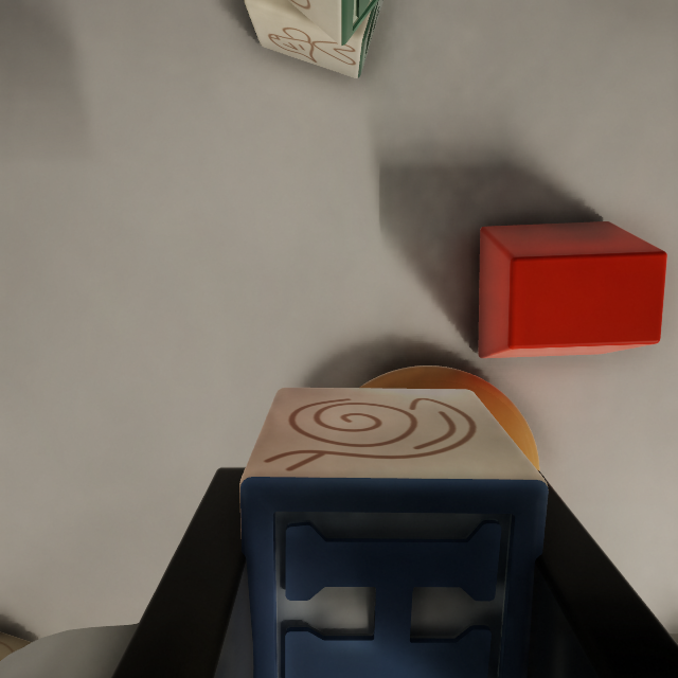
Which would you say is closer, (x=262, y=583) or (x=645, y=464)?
(x=262, y=583)

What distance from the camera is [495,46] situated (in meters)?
0.156

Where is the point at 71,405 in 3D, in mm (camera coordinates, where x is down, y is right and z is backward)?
(22, -88, -175)

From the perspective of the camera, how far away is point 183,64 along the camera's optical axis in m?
0.157

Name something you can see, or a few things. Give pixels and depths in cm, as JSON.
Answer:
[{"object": "red block", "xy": [566, 273], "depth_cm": 13.5}]

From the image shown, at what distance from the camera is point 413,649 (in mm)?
53

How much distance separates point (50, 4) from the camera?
155mm

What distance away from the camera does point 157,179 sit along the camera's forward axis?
0.163m

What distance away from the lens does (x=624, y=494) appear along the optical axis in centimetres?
18.0

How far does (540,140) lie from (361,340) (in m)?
0.081

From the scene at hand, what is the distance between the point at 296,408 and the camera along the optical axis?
0.069m

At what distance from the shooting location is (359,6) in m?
0.115

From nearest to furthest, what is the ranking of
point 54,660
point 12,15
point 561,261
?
1. point 54,660
2. point 561,261
3. point 12,15

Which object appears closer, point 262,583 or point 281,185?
point 262,583

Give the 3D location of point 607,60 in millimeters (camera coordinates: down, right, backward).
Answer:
(-81, 79, -157)

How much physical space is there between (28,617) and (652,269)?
0.747ft

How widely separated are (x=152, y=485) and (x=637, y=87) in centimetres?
19.6
